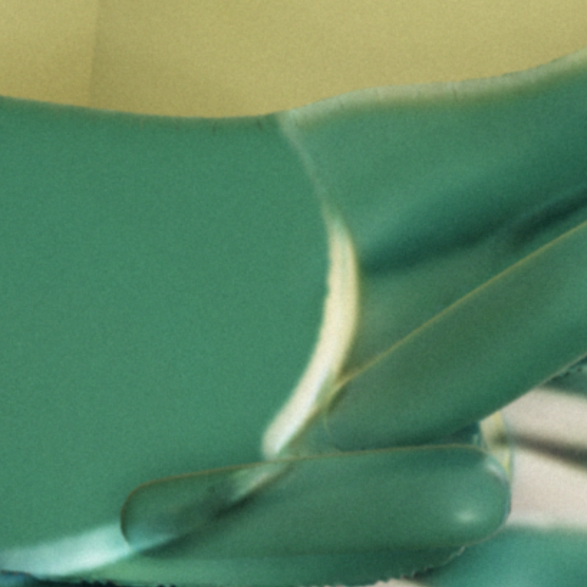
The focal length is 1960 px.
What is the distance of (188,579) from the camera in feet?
0.937

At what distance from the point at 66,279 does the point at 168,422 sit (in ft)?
0.106

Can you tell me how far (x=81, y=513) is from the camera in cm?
29.2

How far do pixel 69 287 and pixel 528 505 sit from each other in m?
0.081

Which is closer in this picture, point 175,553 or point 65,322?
point 175,553

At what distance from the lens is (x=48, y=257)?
31.9cm

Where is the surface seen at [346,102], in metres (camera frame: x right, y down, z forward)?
(0.009, -0.033, 0.339)

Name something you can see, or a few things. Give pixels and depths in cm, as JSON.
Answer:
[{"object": "teal glove", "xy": [317, 439], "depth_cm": 29.7}]

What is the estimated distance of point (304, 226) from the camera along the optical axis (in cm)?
32.2

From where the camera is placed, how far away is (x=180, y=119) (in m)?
0.341

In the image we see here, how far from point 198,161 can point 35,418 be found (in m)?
0.056

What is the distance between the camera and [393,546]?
285 mm

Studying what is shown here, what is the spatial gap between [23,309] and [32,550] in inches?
1.70

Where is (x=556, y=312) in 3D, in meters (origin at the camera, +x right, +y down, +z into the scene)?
(0.039, 0.003, 0.290)

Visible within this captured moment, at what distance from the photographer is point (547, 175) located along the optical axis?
0.319 metres

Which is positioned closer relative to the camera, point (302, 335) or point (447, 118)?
point (302, 335)

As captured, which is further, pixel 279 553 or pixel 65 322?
pixel 65 322

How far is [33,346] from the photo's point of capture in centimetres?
30.9
